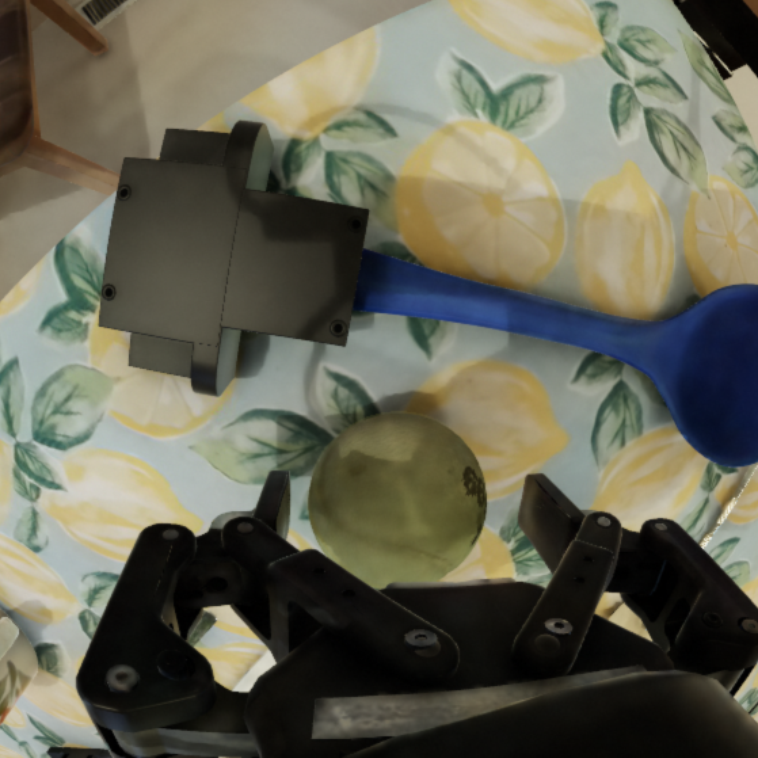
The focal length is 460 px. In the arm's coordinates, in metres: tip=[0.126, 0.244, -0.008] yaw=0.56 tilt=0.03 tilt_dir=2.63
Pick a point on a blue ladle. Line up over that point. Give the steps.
Blue ladle: at (711, 373)
Where the gripper would land: (396, 454)
Offset right in the image ≈ 0.170 m
Offset up in the image ≈ 0.043 m
Image right, in the arm's axes = (cos(yaw), sin(yaw)) = (cos(0.56), sin(0.56)) = (0.847, 0.531)
Image up, in the arm's axes = (-sin(yaw), cos(yaw)) = (-0.531, 0.847)
Move = offset right × image right + offset up × image up = 0.170 × (0.847, 0.531) + 0.043 × (-0.531, 0.847) = (0.121, 0.127) m
New position = tip + move = (0.126, 0.244) + (0.121, 0.127) = (0.247, 0.371) m
Distance to move = √(0.121² + 0.127²) = 0.175 m
Lined up before the move (within 0.02 m)? 0.175 ≥ 0.02, so no
